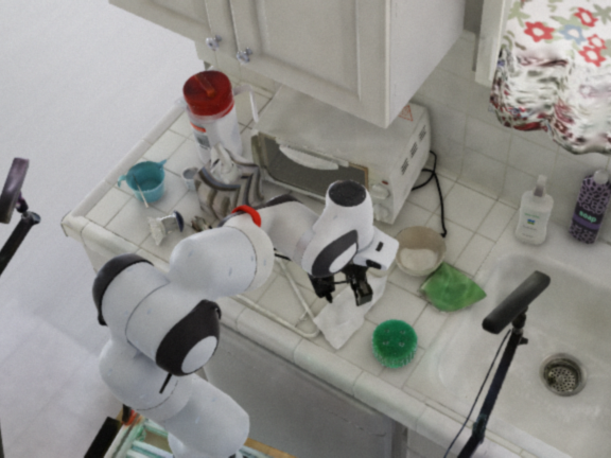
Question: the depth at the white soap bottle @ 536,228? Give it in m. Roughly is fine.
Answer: 2.2 m

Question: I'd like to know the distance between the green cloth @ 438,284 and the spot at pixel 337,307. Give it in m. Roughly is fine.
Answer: 0.2 m

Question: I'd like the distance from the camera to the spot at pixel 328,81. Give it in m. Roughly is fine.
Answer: 1.9 m

